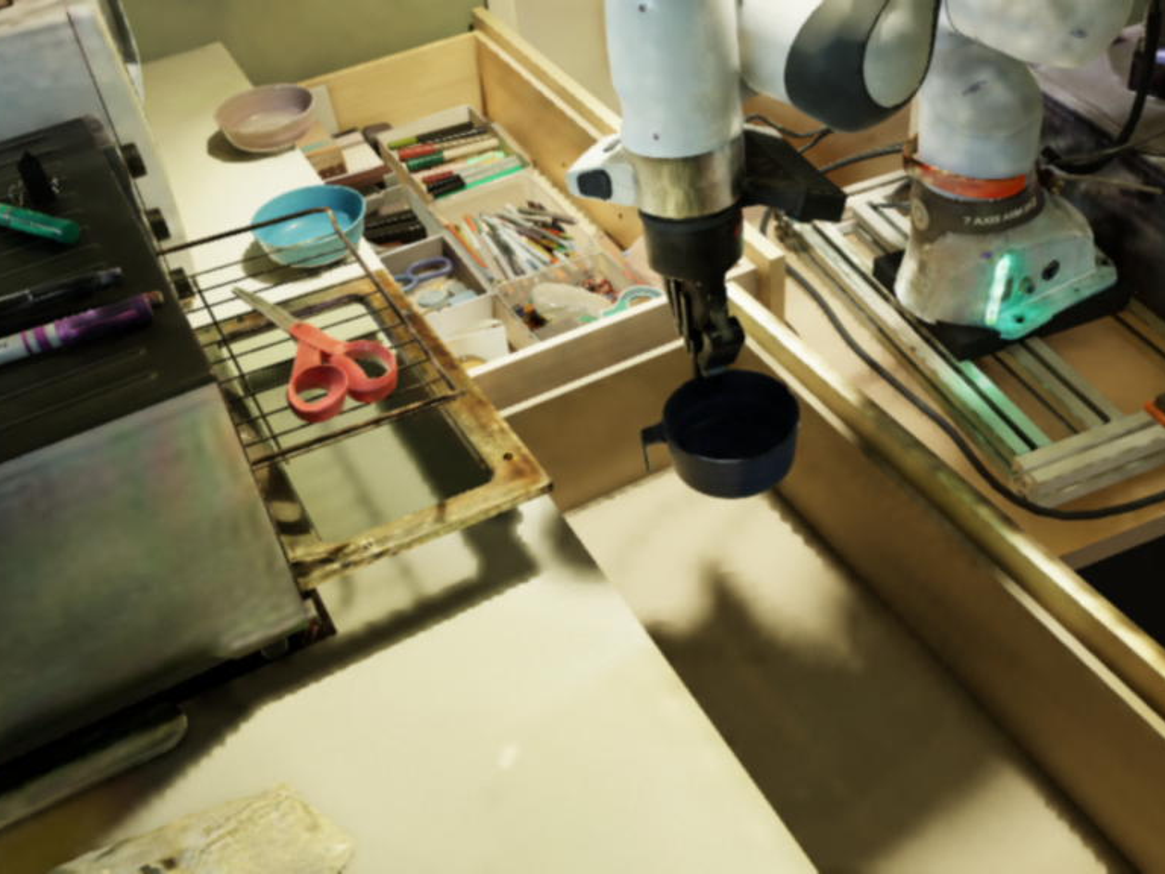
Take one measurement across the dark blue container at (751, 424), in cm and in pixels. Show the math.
Physical span ≈ 11.2 cm
Edges: (655, 423), (796, 442)
Span in the image = √((796 - 655)² + (442 - 423)²) = 142 px
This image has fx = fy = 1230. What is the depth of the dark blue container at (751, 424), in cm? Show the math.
Depth = focal length · physical span / span in the image = 1230 · 11.2 / 142 = 97.0 cm
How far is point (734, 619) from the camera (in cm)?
115.8
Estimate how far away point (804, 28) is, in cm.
78.3
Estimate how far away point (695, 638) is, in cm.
114.6
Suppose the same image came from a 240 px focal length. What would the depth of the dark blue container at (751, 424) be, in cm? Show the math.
Depth = focal length · physical span / span in the image = 240 · 11.2 / 142 = 18.9 cm
